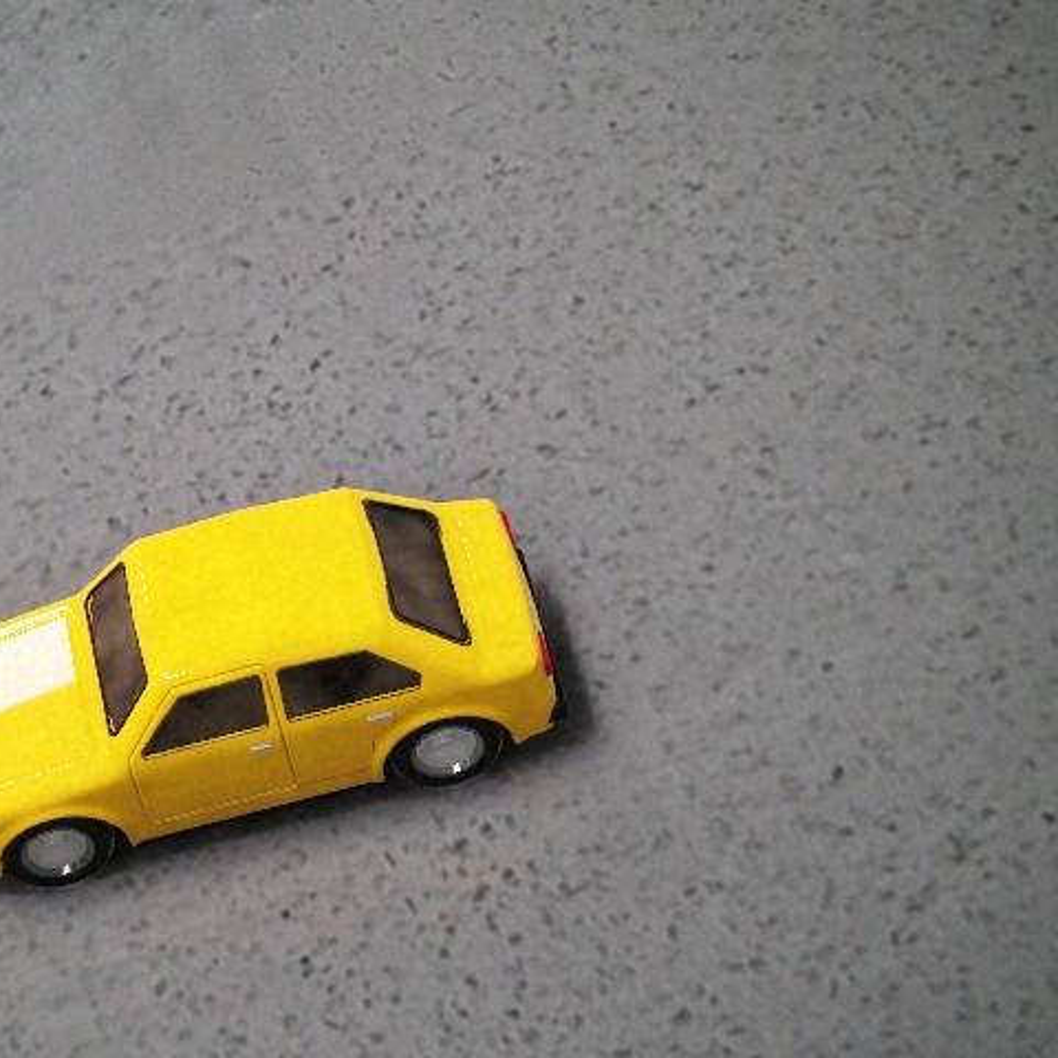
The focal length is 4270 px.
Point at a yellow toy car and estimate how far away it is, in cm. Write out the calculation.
Position in the image: (270, 660)
Endpoints: (197, 522), (272, 812)
Size in pixels = sqrt((272 - 197)^2 + (812 - 522)^2) = 300 px
Actual size ≈ 5.1 cm
Distance = focal length * actual size / size in pixels = 4270 * 5.1 / 300 = 72.6 cm
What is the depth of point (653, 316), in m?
0.796
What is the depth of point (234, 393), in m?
0.804
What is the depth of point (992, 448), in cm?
75.6
